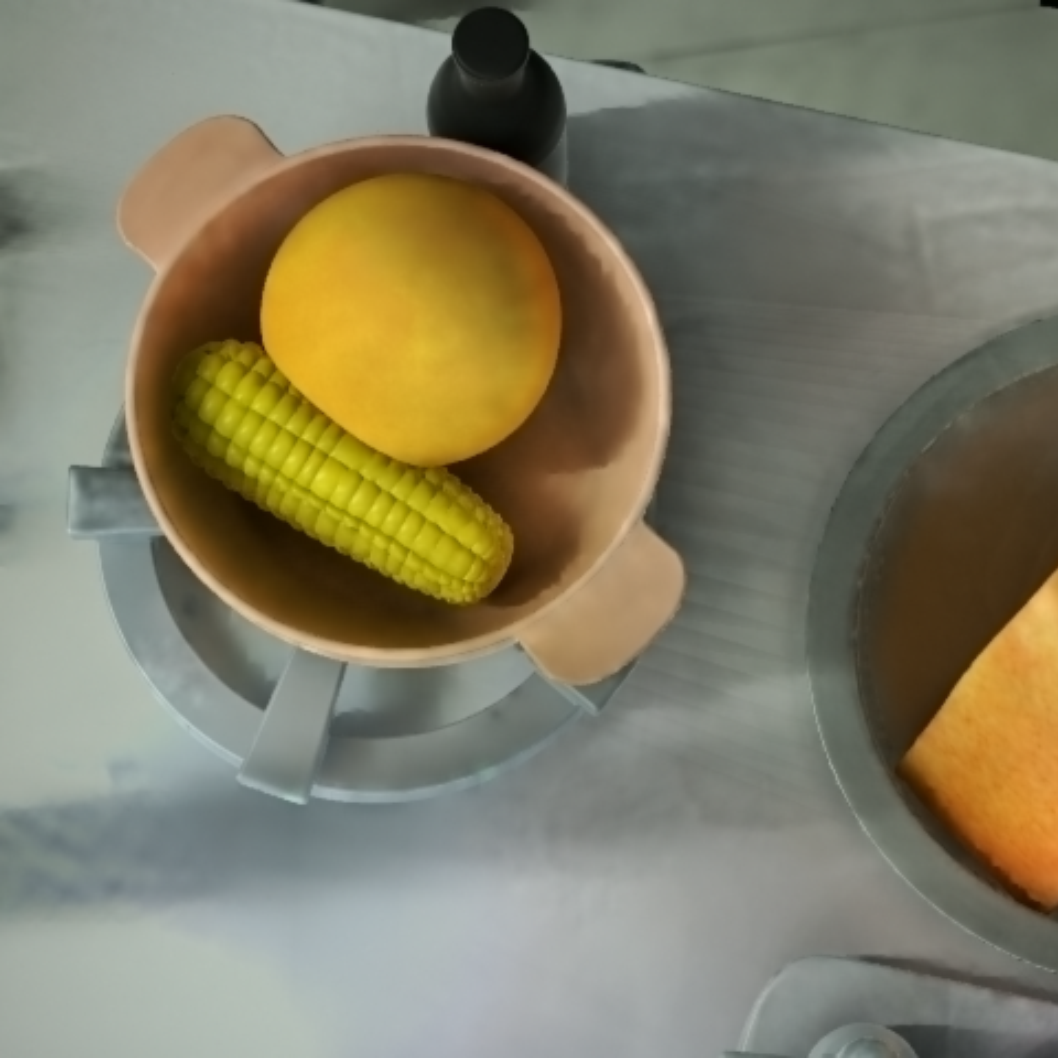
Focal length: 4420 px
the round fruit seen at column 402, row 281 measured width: 6.6 centimetres
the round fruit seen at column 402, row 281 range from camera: 95.7 centimetres
